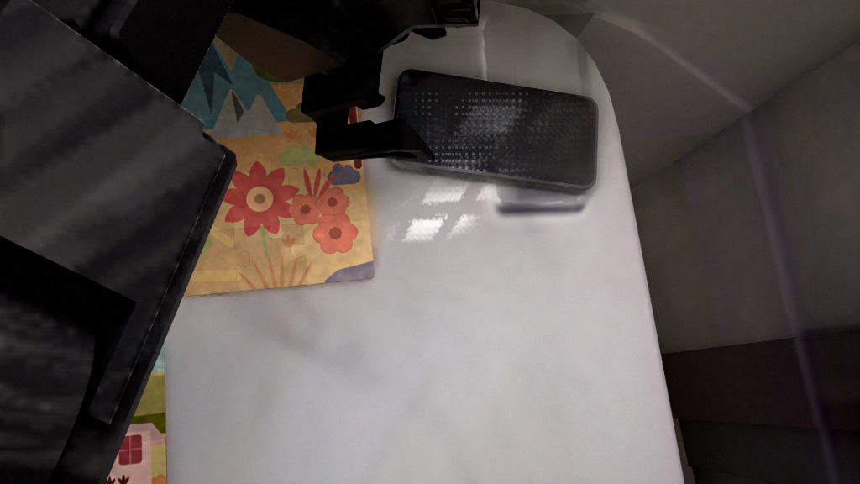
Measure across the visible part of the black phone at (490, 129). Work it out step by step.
Actual size ≈ 17.3 cm
Edges: (393, 116), (597, 144)
Size in the image = √((597 - 393)² + (144 - 116)²) = 206 px
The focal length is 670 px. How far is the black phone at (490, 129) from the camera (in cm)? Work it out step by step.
Distance = focal length · actual size / size in the image = 670 · 17.3 / 206 = 56.3 cm
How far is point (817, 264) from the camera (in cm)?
88.2
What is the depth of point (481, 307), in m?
0.527
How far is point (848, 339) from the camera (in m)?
0.838
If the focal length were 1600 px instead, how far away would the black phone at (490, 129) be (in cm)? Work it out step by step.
Distance = focal length · actual size / size in the image = 1600 · 17.3 / 206 = 134.4 cm
